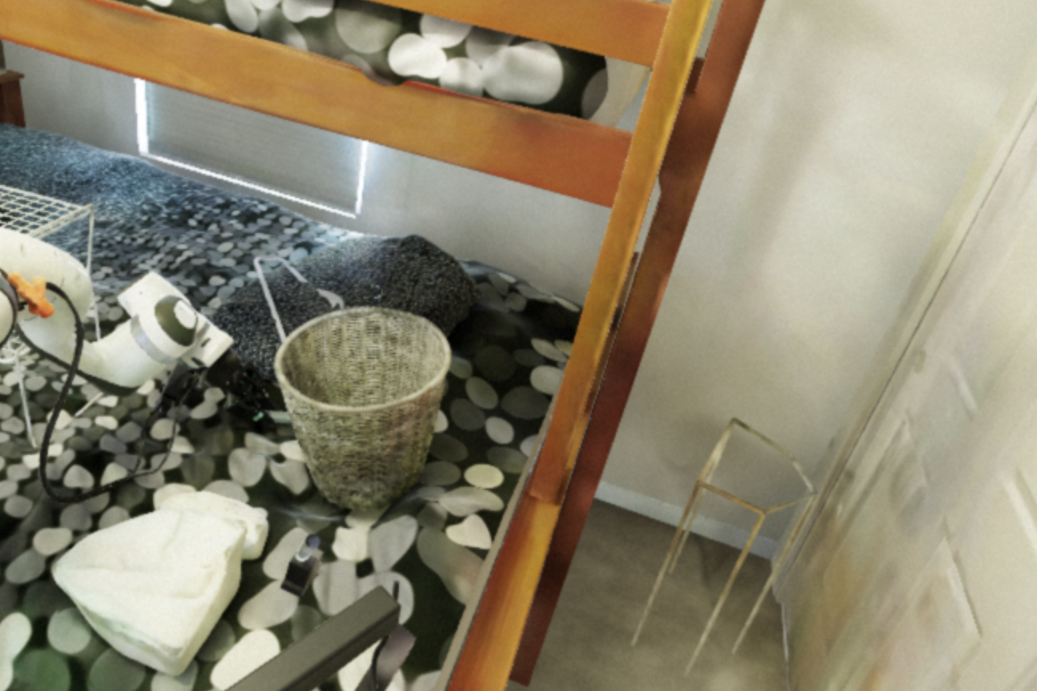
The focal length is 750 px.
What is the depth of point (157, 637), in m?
0.953
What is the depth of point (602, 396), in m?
1.444
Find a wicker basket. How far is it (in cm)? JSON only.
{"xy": [361, 450], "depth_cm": 114.7}
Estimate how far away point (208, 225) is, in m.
2.114
